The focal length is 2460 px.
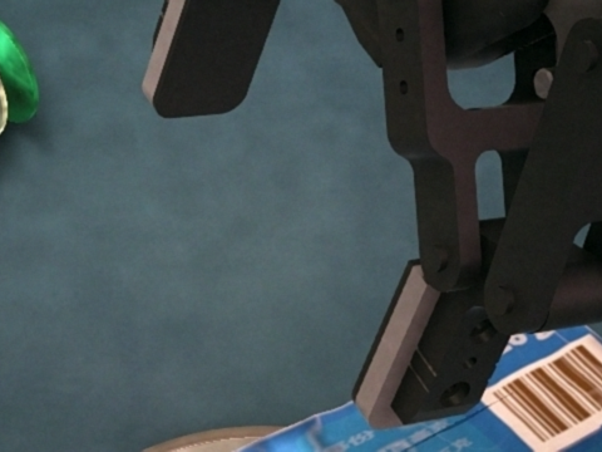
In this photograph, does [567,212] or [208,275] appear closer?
[567,212]

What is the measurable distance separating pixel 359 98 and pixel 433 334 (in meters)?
0.348

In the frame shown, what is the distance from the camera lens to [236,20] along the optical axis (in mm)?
503

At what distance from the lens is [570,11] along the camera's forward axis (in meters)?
0.404

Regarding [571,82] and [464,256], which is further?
[464,256]

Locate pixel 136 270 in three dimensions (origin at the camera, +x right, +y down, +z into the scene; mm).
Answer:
(-48, 13, 721)

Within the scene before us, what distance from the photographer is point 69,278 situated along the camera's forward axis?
71.6 cm

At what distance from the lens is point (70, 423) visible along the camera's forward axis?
2.225 ft

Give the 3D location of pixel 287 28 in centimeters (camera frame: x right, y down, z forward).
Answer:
(-0.4, -6.4, 80.4)

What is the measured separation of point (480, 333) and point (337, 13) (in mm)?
379

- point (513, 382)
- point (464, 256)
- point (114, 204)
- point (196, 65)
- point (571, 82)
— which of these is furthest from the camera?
point (114, 204)

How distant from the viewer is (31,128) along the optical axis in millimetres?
758

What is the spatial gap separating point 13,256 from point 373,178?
0.380 feet

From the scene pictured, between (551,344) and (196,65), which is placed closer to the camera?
(196,65)

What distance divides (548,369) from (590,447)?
2.4cm

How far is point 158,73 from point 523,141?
0.339ft

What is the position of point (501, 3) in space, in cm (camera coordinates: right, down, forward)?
(3.3, -3.7, 40.9)

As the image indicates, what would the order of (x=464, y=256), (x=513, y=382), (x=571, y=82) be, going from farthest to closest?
(x=513, y=382), (x=464, y=256), (x=571, y=82)

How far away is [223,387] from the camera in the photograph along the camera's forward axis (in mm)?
693

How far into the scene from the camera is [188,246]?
2.395 ft

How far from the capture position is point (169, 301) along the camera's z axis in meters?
0.714

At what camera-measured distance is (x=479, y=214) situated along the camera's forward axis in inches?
29.63

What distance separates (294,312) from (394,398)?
0.865 ft
